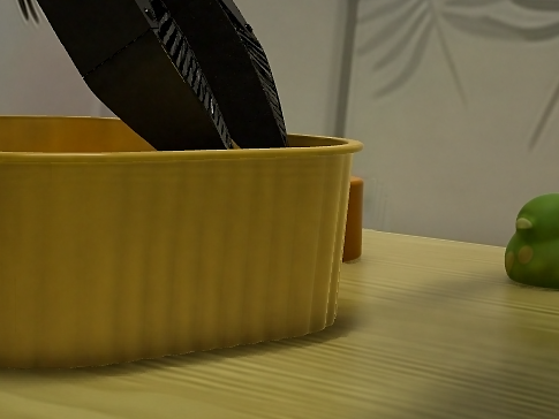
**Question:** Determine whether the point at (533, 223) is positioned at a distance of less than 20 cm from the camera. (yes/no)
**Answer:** No

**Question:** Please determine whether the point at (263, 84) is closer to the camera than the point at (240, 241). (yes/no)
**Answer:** No

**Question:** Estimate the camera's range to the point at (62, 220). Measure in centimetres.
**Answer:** 32.2

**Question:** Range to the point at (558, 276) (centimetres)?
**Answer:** 47.0

